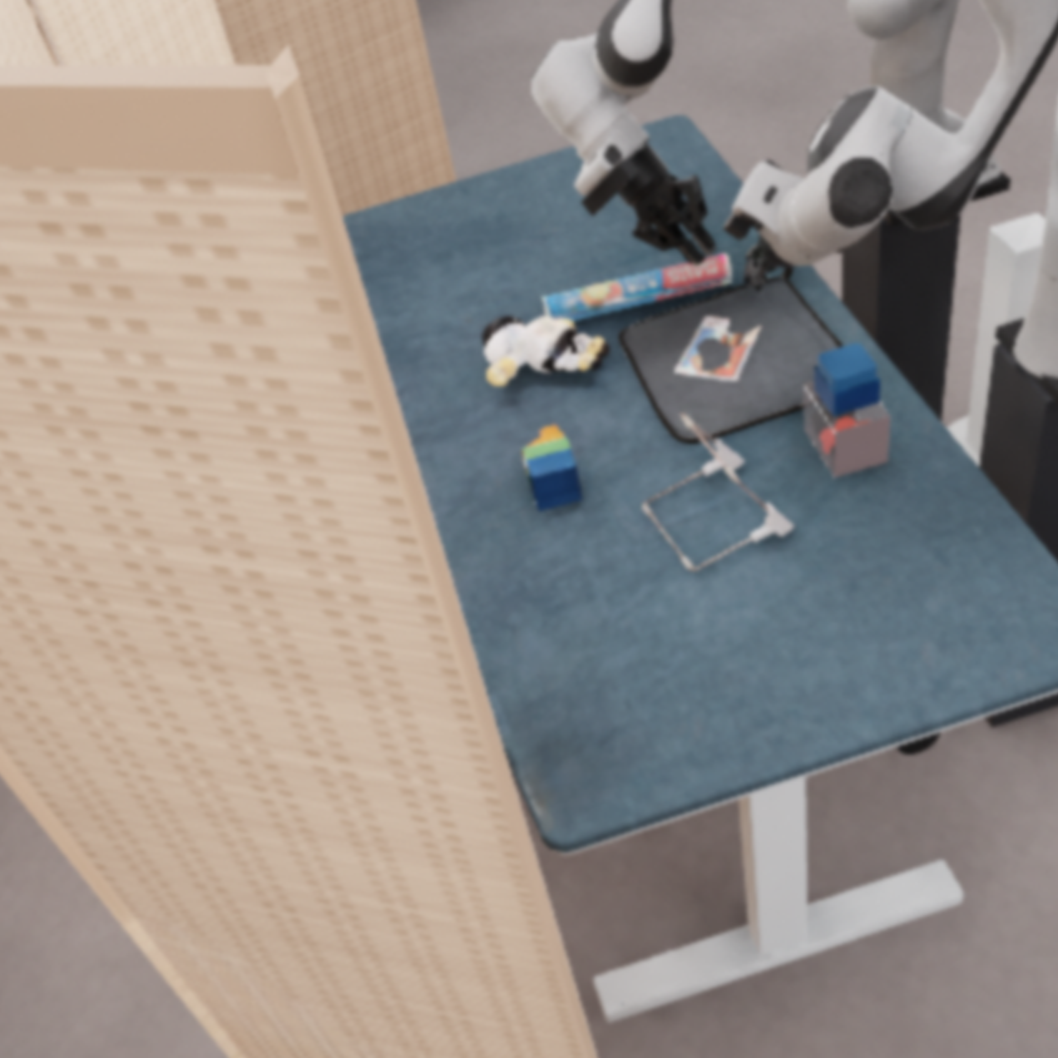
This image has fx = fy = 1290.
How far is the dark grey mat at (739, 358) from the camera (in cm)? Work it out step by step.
Real size ≈ 28.8 cm
Opposite edges: (644, 393), (827, 327)
Size in the image = √((827 − 644)² + (393 − 327)²) = 195 px
Distance from the camera = focal length × real size ÷ size in the image = 1290 × 28.8 ÷ 195 = 190.5 cm
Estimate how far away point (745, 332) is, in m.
1.92
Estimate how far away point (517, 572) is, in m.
1.68
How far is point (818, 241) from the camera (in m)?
1.43
